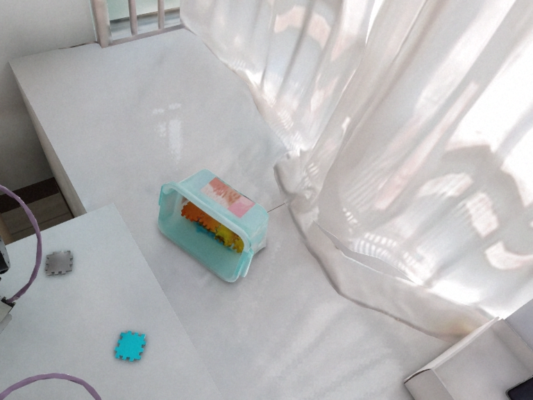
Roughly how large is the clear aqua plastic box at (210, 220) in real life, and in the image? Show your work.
Real size: about 27.5 cm
Edges: (161, 187), (256, 252)
Size in the image = sqrt((256 - 161)^2 + (252 - 187)^2) = 115 px
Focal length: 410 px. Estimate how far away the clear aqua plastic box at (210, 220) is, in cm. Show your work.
Distance = focal length * real size / size in the image = 410 * 27.5 / 115 = 98.0 cm
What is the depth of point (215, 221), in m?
1.046
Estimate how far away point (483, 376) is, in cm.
87.6
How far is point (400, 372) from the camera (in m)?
0.933
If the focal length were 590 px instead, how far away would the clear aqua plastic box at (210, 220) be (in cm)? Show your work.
Distance = focal length * real size / size in the image = 590 * 27.5 / 115 = 141.1 cm
